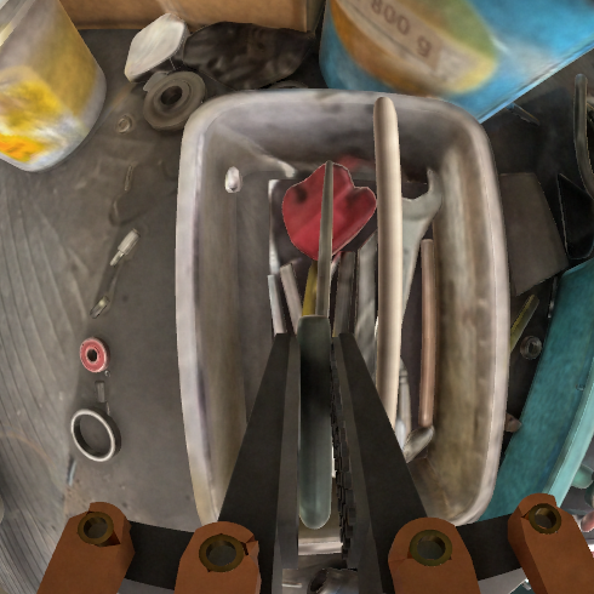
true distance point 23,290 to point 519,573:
24.8 centimeters
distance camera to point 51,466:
16.5 centimeters
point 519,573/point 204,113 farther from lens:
Point 204,113
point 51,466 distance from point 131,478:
6.6 centimeters
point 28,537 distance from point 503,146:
43.9 centimeters
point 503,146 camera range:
15.8 centimeters
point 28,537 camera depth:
16.7 centimeters
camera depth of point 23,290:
16.6 centimeters
